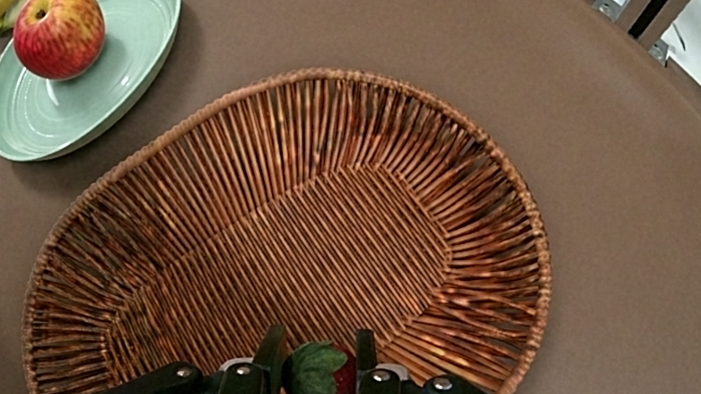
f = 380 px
in-plane offset from the gripper's centerline to the brown wicker basket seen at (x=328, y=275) ... right 0.0 cm, then up 2.4 cm
the red apple left/right from fingers ... left 19.2 cm
tool tip to the brown wicker basket along axis ... 3.4 cm
end effector to the red apple axial ... 3.5 cm
